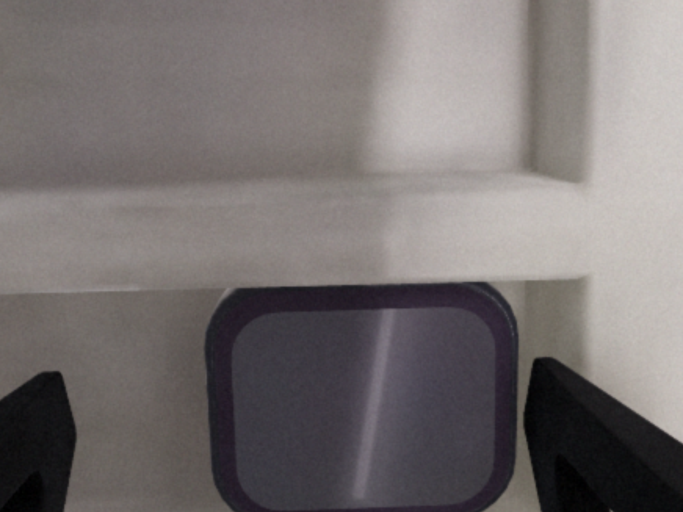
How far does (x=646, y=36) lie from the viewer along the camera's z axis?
0.332 ft

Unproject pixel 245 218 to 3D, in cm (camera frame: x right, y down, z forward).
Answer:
(-1.4, -0.5, 10.5)

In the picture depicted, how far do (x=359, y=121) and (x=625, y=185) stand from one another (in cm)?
4.4

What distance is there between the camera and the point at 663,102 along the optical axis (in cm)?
10.3

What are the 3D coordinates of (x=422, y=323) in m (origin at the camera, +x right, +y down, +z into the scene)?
(0.012, 0.010, 0.114)

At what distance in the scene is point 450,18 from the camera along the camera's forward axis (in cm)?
12.2

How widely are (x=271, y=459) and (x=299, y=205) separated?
42 millimetres

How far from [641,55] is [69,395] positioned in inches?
4.23

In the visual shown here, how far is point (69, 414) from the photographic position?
115 millimetres

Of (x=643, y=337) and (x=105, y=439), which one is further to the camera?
(x=105, y=439)

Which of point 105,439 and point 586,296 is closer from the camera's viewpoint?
point 586,296

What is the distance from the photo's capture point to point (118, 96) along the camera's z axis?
121 mm

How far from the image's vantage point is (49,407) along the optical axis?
4.17 inches

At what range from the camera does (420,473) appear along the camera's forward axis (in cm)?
11.9

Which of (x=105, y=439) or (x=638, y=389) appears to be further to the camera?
(x=105, y=439)

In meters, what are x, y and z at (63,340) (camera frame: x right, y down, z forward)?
(-0.049, 0.015, 0.129)

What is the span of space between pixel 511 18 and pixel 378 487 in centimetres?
8.0

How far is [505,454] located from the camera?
0.12m

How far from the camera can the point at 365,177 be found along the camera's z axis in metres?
0.12

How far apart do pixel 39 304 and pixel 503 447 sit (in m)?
0.08
